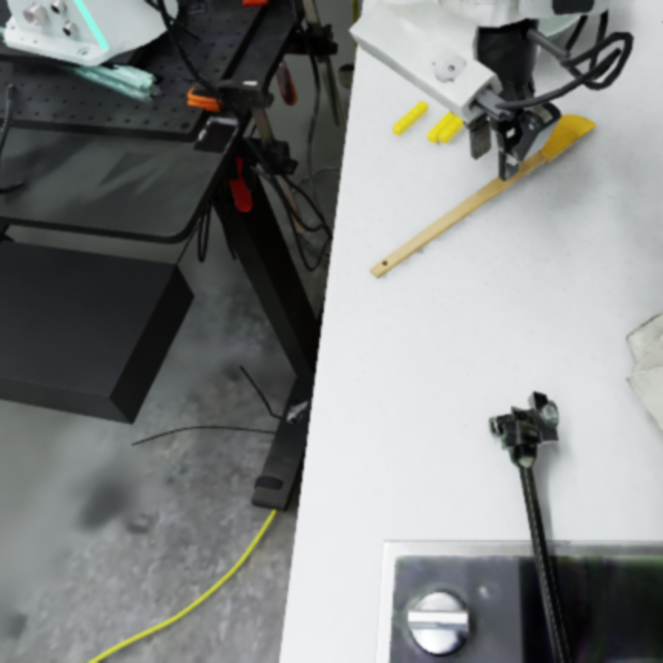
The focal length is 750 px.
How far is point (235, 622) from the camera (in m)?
1.41
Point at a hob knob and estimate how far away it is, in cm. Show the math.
Pixel: (448, 625)
Opposite edges: (439, 591), (439, 656)
Apparent size = 656 − 591 = 65 px
True size ≈ 4.2 cm
Distance from the camera = focal length × true size / apparent size = 750 × 4.2 / 65 = 48.5 cm
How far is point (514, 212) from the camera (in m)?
0.74
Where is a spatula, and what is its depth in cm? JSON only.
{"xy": [557, 141], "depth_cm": 77.2}
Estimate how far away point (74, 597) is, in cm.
147.2
